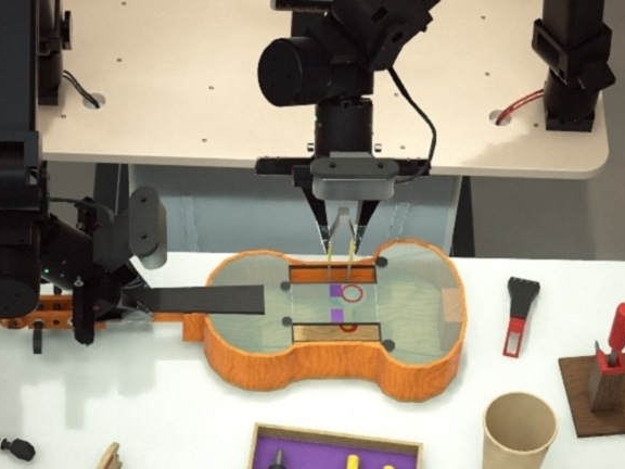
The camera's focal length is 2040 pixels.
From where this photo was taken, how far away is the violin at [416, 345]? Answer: about 1.99 metres
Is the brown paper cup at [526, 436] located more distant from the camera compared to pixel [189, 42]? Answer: no
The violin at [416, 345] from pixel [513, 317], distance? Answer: about 0.12 metres
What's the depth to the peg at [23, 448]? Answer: about 1.94 metres
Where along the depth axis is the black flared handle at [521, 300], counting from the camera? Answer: about 2.08 metres
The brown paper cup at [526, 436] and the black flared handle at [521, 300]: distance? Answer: about 0.17 metres
